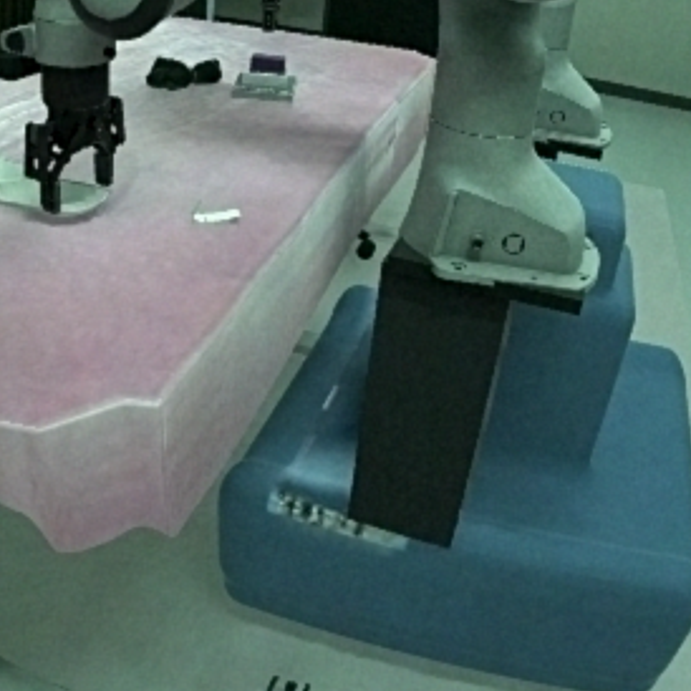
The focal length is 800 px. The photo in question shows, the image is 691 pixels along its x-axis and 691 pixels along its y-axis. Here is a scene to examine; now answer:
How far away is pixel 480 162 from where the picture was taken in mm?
761

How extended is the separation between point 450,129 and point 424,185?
2.82 inches

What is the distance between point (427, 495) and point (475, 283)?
315mm

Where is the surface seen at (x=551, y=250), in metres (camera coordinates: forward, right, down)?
(0.787, 0.207, -0.092)

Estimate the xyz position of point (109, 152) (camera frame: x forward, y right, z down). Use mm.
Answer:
(862, -269, -212)

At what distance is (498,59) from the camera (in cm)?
70.7

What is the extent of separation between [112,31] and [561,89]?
771mm

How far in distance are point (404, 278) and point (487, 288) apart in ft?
0.304

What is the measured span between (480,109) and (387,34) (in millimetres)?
1735

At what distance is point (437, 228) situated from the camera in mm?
795

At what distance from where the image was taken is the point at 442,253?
0.809 m

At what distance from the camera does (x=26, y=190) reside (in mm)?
873

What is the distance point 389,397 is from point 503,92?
0.375 meters

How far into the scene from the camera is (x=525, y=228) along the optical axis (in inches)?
30.64

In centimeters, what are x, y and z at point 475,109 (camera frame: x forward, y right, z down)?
(73.5, 12.5, -22.3)

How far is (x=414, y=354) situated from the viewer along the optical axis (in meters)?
0.884

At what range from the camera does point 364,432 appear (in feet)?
3.173

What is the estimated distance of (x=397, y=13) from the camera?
2259 mm
